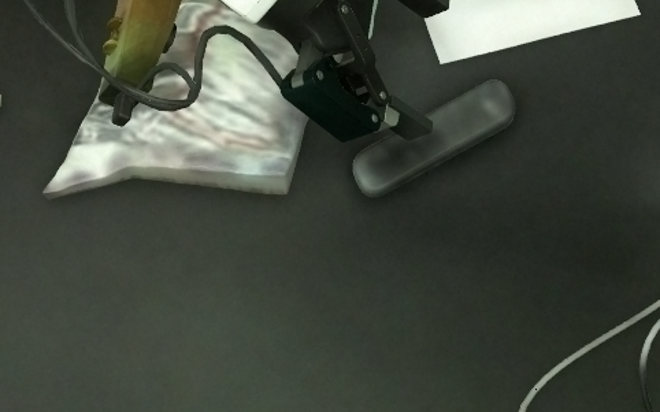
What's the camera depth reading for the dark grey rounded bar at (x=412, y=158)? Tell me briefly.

1.46 metres, roughly.

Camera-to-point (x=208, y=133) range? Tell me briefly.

Approximately 1.45 metres.

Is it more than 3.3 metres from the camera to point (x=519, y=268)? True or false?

false

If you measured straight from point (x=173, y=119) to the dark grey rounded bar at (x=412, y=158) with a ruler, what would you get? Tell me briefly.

It's about 0.15 metres.

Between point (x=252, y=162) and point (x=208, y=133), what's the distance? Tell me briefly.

The distance is about 0.04 metres.

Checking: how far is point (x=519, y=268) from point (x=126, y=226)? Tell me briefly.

About 0.25 metres, straight-line.

